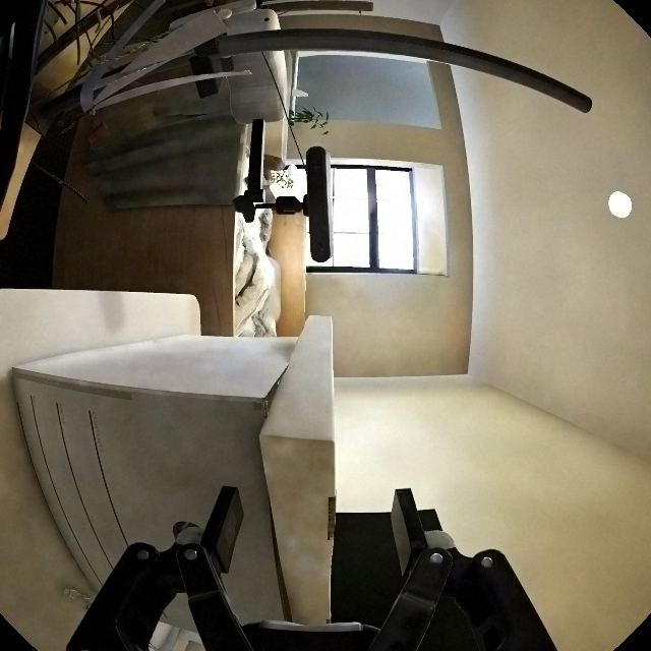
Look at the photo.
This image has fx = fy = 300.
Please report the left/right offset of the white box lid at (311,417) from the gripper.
left 0.4 cm

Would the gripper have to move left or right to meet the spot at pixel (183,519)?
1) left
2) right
1

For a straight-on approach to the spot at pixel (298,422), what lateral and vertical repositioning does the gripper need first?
left 1.1 cm, up 1.8 cm

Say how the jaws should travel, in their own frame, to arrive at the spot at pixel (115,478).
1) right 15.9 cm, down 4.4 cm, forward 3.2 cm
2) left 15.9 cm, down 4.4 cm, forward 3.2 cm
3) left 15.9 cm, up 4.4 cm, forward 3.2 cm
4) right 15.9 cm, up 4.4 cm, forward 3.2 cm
2

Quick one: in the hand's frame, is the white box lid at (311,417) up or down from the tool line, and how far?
up 1.7 cm

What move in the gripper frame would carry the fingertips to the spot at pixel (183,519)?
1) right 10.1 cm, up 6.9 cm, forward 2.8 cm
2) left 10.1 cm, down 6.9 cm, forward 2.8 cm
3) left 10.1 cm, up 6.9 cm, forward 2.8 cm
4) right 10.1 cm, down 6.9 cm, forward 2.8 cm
2

